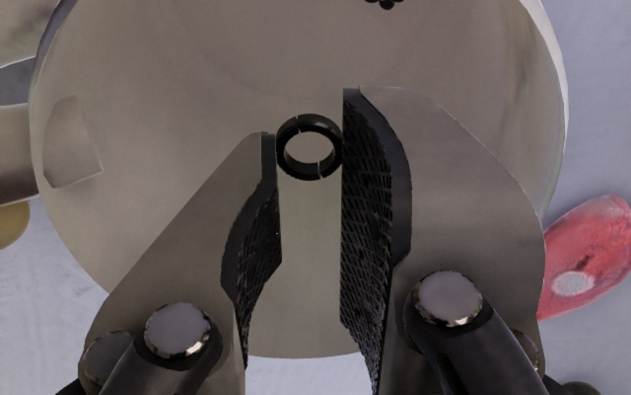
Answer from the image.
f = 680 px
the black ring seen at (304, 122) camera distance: 124 millimeters
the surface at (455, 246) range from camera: 86 millimeters
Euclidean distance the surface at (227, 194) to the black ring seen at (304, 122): 24 millimeters
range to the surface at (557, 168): 126 millimeters
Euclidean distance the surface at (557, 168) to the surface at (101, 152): 97 millimeters
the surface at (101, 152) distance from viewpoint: 154 millimeters
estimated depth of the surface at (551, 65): 115 millimeters
